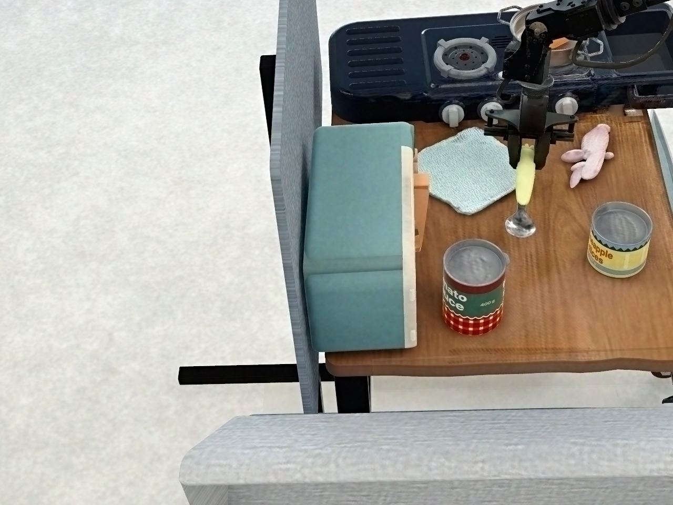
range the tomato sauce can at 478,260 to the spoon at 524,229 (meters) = 0.10
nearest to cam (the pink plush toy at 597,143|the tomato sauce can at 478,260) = tomato sauce can
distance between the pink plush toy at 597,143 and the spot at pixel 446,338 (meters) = 0.34
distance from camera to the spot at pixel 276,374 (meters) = 2.06
